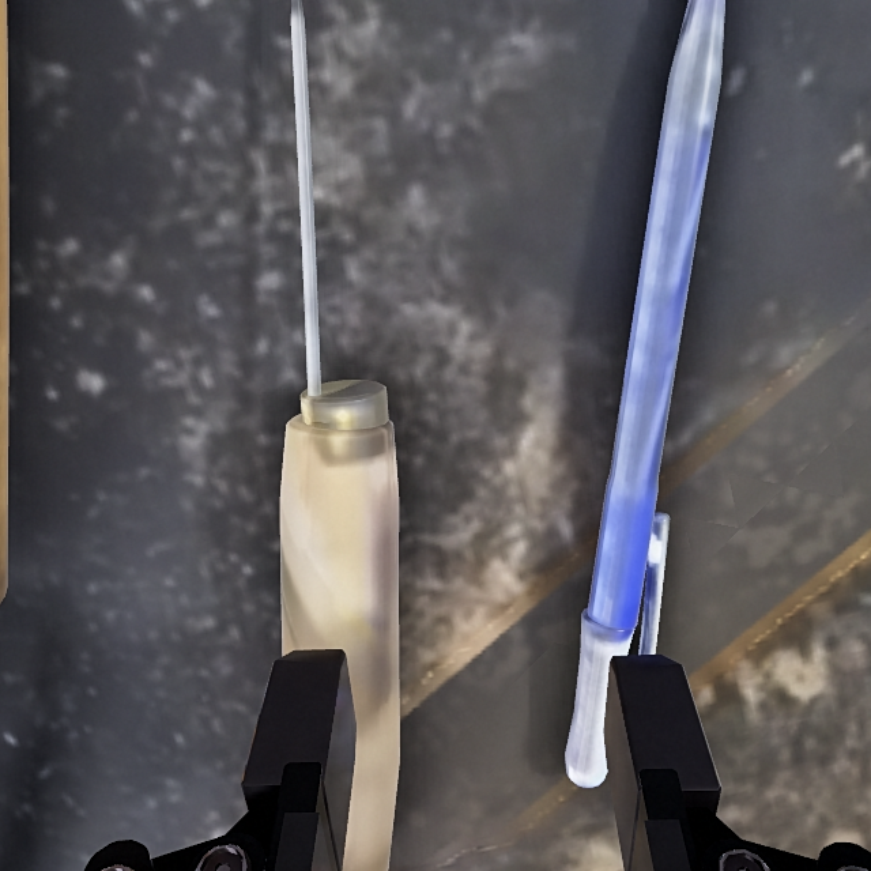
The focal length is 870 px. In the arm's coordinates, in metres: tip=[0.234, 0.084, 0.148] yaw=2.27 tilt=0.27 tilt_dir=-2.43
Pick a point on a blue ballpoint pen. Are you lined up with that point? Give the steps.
Blue ballpoint pen: pixel (638, 436)
Spot straight below the gripper: (473, 531)
Offset right in the image ≈ 0.026 m
Offset up in the image ≈ 0.021 m
Image right, in the arm's axes = (cos(yaw), sin(yaw)) = (cos(2.27), sin(2.27)) = (-0.644, 0.765)
Image up, in the arm's axes = (-sin(yaw), cos(yaw)) = (-0.765, -0.644)
Move = offset right · image right + offset up · image up = 0.026 · (-0.644, 0.765) + 0.021 · (-0.765, -0.644) = (-0.033, 0.006) m
Target = tip + move = (0.234, 0.084) + (-0.033, 0.006) = (0.201, 0.090) m
Length of the move = √((-0.033)² + 0.006²) = 0.034 m
Lined up (within 0.02 m)? 0.034 ≥ 0.02, so no
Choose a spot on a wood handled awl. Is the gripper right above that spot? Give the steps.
Wood handled awl: pixel (320, 610)
Spot straight below the gripper: (473, 531)
Offset right in the image ≈ -0.025 m
Offset up in the image ≈ -0.004 m
Image right, in the arm's axes = (cos(yaw), sin(yaw)) = (cos(2.27), sin(2.27)) = (-0.644, 0.765)
Image up, in the arm's axes = (-sin(yaw), cos(yaw)) = (-0.765, -0.644)
Move = offset right · image right + offset up · image up = -0.025 · (-0.644, 0.765) + (-0.004) · (-0.765, -0.644) = (0.019, -0.017) m
Target = tip + move = (0.234, 0.084) + (0.019, -0.017) = (0.253, 0.067) m
Length of the move = √(0.019² + (-0.017)²) = 0.025 m
Lined up (within 0.02 m)? 0.025 ≥ 0.02, so no
